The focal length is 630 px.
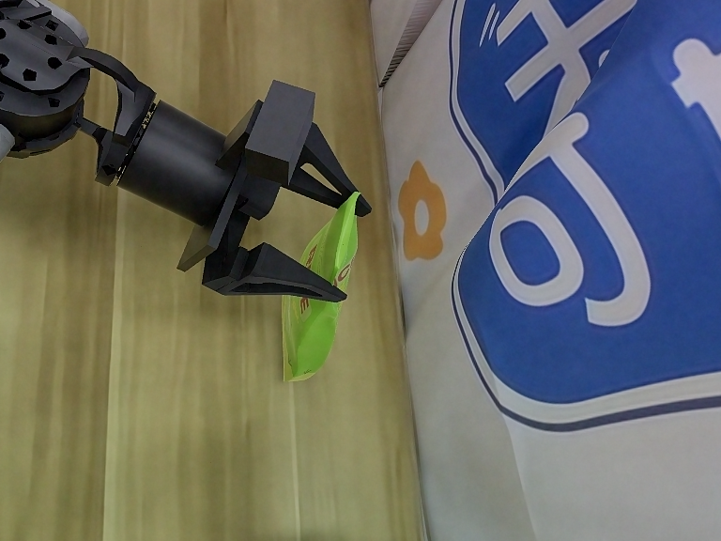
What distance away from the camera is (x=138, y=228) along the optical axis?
63.1 cm

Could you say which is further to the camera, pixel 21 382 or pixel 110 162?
pixel 21 382

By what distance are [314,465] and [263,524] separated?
0.070 m

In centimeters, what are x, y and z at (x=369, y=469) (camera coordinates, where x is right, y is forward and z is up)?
(0.9, 62.7, -19.8)

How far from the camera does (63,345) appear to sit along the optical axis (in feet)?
1.897

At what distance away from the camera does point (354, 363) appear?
2.151 feet

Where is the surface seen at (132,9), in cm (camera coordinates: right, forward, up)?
(-25.4, 70.4, 29.1)

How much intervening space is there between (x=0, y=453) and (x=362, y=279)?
0.374 meters

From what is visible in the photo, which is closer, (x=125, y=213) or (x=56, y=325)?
(x=56, y=325)

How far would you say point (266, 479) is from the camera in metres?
0.595

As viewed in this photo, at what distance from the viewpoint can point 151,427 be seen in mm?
579

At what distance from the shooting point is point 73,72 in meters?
0.322

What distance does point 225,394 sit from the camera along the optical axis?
1.993 ft

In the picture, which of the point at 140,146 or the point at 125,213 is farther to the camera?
the point at 125,213

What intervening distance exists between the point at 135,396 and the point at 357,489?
0.230 meters

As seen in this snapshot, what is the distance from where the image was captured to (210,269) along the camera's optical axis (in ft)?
1.300

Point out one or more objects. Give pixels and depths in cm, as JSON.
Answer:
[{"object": "green rice bag", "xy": [307, 348], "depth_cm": 51.4}]

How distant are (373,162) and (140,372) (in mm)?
346
